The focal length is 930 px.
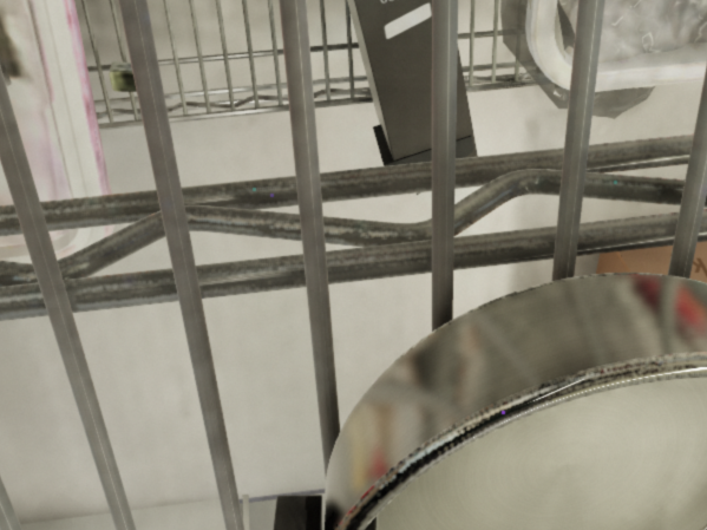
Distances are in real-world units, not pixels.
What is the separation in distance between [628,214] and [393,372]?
95.3 centimetres

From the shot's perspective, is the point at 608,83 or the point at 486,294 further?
the point at 486,294

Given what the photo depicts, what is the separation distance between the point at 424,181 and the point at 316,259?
0.034m

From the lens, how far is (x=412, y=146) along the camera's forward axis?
0.672 m

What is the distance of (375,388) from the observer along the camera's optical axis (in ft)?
0.480

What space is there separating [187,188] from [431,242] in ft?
0.150

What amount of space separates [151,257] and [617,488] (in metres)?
0.872

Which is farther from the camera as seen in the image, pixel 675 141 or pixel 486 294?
pixel 486 294

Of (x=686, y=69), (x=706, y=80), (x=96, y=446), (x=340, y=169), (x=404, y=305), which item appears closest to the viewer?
(x=706, y=80)

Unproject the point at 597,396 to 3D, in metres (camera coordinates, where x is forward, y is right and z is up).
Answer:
(0.159, 0.042, -0.022)

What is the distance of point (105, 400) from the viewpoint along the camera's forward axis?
1118 millimetres

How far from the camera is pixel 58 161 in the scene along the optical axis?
1.968 feet

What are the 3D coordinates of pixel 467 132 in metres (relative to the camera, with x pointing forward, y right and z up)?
(0.670, 0.083, 0.096)

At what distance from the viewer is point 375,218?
3.304ft

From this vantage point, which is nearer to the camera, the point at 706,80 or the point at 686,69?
the point at 706,80

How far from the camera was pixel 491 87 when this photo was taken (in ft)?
2.569

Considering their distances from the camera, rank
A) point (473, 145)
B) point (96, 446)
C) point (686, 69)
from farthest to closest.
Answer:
point (473, 145), point (686, 69), point (96, 446)

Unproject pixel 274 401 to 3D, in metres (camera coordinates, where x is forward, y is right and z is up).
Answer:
(1.152, -0.098, -0.170)

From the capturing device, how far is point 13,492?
1193 millimetres

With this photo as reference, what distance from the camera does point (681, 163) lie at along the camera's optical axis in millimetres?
171

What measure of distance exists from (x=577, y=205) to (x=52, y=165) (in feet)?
1.696

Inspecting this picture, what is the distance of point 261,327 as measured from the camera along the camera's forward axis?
42.47 inches

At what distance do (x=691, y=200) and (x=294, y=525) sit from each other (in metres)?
0.080
